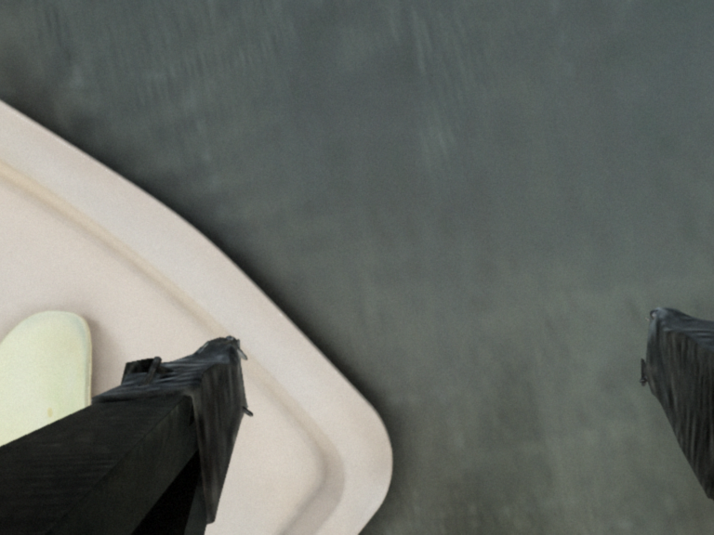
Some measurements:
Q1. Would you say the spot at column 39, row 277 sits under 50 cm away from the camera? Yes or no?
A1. yes

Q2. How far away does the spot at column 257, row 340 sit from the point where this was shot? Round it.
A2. around 20 cm

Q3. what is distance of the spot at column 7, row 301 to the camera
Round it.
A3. around 22 cm

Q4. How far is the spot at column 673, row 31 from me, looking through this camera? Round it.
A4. around 20 cm

